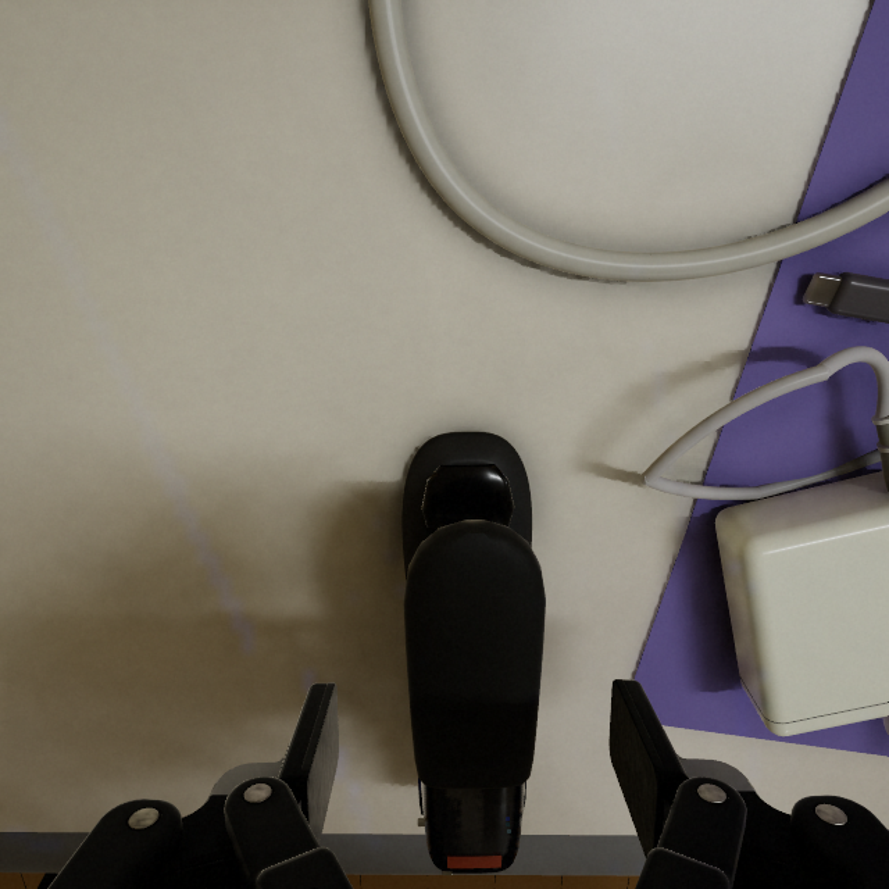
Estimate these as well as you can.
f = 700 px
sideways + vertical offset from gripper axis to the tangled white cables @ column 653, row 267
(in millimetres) right by 44 millimetres, then up by 109 millimetres
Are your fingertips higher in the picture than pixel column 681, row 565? no
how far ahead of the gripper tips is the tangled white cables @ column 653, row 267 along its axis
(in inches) approx. 0.6 inches
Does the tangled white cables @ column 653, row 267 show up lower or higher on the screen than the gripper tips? higher
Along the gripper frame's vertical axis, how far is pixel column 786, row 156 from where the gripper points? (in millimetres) up by 135 millimetres
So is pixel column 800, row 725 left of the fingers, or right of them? right
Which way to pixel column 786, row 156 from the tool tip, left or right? right
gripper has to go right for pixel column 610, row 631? yes
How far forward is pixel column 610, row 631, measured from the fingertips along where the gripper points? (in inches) approx. 1.9 inches
